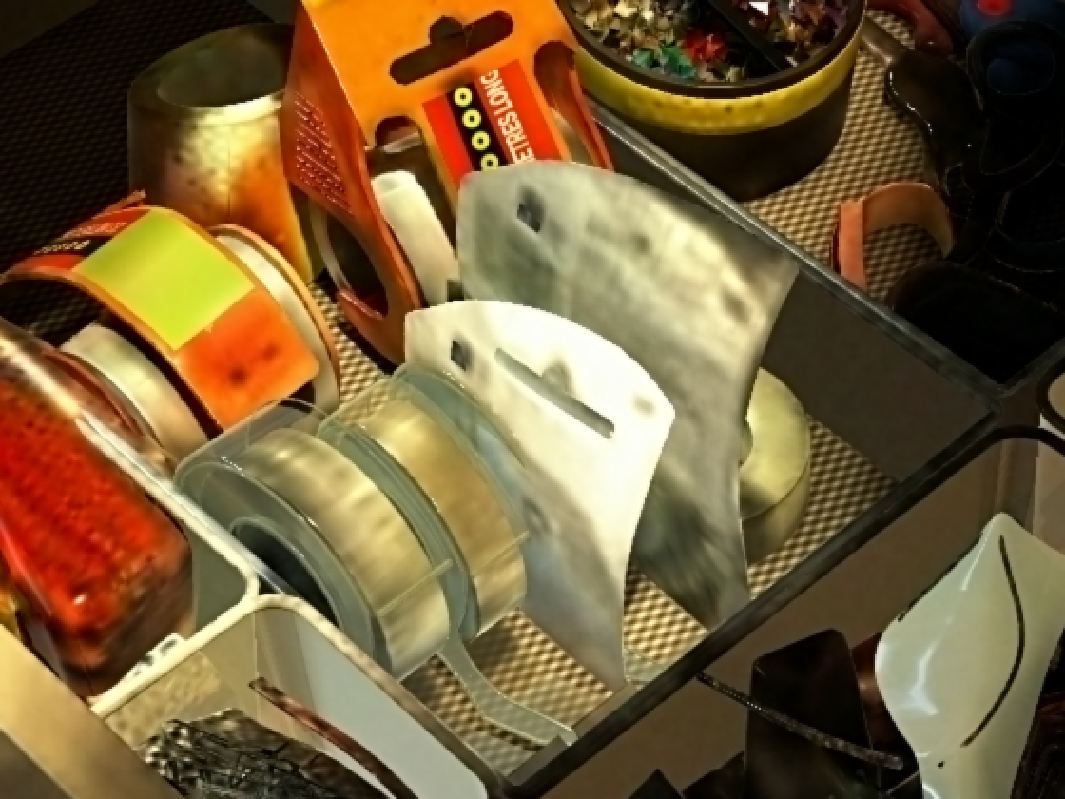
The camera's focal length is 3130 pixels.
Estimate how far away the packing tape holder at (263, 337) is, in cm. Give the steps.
True size ≈ 5.4 cm
Edges: (98, 399), (278, 253)
Size in pixels = sqrt((278 - 98)^2 + (399 - 253)^2) = 232 px
Distance from the camera = focal length * true size / size in pixels = 3130 * 5.4 / 232 = 72.9 cm
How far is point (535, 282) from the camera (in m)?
0.67
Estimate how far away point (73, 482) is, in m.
0.68
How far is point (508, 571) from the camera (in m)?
0.67
